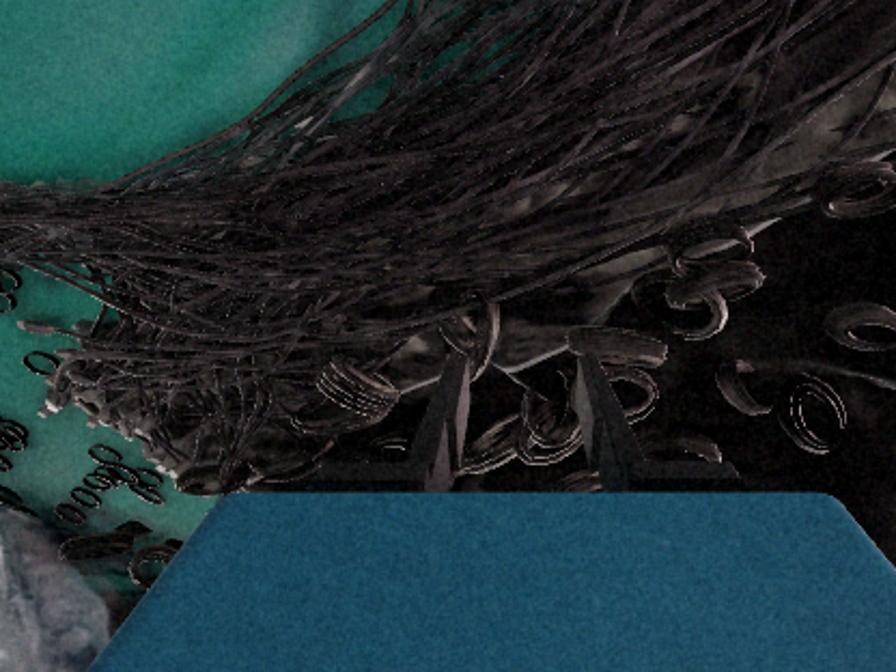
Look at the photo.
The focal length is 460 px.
Query: From the tips of the fingers, how far is it to point [52, 42]?
Result: 34.6 centimeters.
Query: Point [709, 26] or point [593, 233] — which is the hand nearer to?
Result: Point [593, 233].
